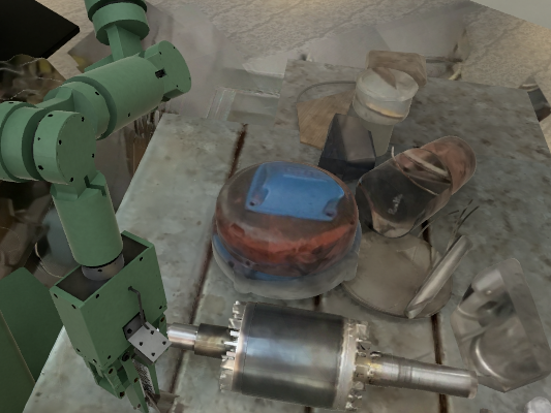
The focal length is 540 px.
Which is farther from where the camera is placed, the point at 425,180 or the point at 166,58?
the point at 425,180

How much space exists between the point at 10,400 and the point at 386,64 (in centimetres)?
106.5

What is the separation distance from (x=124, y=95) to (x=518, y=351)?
67.2cm

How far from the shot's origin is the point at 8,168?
1.342 ft

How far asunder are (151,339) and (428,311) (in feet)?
1.646

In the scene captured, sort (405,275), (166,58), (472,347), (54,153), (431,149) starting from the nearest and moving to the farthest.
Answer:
(54,153), (166,58), (472,347), (405,275), (431,149)

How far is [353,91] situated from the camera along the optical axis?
131.9cm

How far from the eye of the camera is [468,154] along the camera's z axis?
104.1cm

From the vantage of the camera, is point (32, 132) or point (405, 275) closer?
point (32, 132)

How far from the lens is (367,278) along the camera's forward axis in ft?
3.025

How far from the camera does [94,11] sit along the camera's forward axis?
27.90 inches

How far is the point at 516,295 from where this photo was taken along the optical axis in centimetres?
87.9

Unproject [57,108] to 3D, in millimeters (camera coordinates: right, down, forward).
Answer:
(-183, -82, 460)

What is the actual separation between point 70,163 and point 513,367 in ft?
2.260

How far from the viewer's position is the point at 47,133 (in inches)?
15.49

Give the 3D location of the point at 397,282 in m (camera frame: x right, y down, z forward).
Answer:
(0.207, 0.129, 0.918)

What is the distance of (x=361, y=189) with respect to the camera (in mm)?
963

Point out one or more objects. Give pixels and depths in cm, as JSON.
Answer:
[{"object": "motor rotor", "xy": [283, 360], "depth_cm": 68.3}, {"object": "black box", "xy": [344, 134], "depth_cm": 110.3}]
